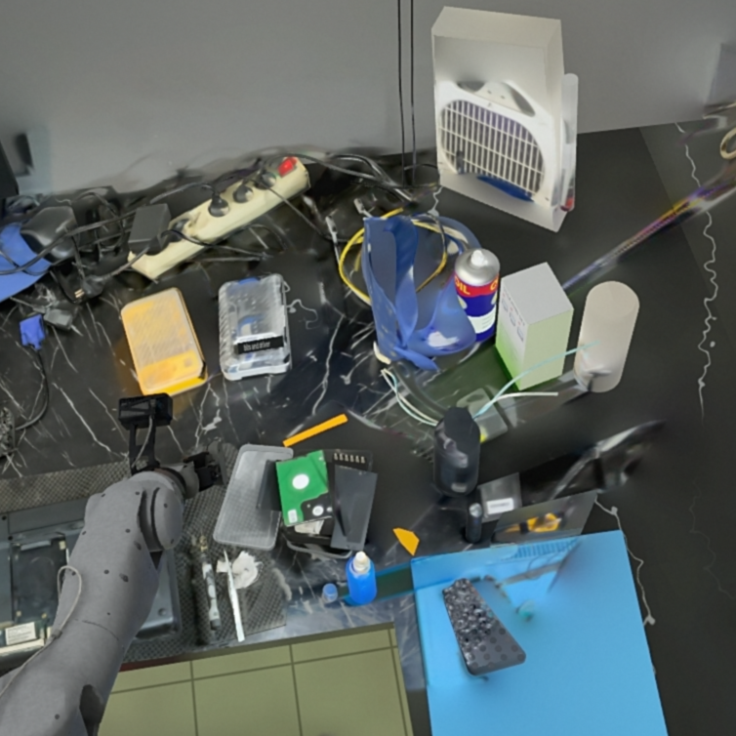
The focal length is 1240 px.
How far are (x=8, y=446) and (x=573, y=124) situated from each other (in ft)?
3.128

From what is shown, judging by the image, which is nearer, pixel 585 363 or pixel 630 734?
pixel 630 734

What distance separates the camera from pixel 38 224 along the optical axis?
2031mm

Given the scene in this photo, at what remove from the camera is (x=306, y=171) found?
2.041m

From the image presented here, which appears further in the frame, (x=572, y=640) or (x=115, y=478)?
(x=115, y=478)

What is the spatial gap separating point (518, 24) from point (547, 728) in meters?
0.948

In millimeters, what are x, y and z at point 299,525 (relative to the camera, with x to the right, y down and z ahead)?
(-96, 220, 1737)

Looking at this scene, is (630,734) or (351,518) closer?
(630,734)

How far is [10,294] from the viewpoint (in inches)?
78.33

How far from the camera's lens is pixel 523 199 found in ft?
6.476

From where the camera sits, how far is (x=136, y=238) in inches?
76.68

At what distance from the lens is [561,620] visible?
167.8 centimetres

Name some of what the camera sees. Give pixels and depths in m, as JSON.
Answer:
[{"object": "green hard drive", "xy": [297, 486], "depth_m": 1.736}, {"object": "spray can", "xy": [468, 270], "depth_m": 1.781}, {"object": "carton", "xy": [534, 298], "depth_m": 1.731}, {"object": "dark bottle", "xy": [456, 469], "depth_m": 1.698}, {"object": "white fan", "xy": [488, 87], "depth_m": 1.796}, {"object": "blue bottle", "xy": [364, 592], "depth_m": 1.670}]

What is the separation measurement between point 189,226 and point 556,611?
2.751ft

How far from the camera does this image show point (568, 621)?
1677 mm

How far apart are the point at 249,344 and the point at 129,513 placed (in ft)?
1.675

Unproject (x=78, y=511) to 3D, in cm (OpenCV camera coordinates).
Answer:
(-40.7, 20.2, 174.6)

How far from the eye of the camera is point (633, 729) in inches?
62.99
